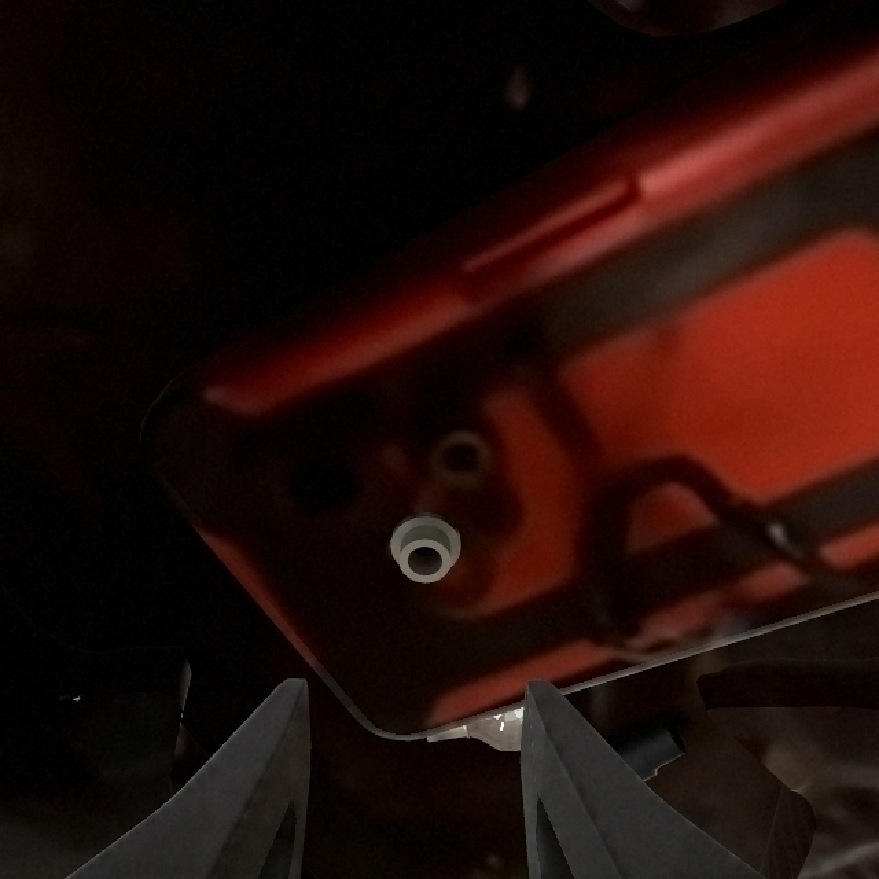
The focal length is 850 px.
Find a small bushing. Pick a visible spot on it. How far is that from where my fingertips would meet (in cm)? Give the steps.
Where the fingertips would meet: at (416, 715), depth ~ 11.4 cm
Small bushing: at (436, 529), depth ~ 14.7 cm
Ahead = object depth - fingertip depth = 14.7 - 11.4 = 3.3 cm
Right of the fingertips ~ 0.2 cm
Down from the fingertips ~ -2.2 cm
Distance = sqrt(ahead**2 + right**2 + down**2) = sqrt(3.3**2 + 0.2**2 + (-2.2)**2) = 4.0 cm
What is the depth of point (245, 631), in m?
0.219
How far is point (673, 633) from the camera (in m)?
0.159
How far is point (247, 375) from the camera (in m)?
0.138
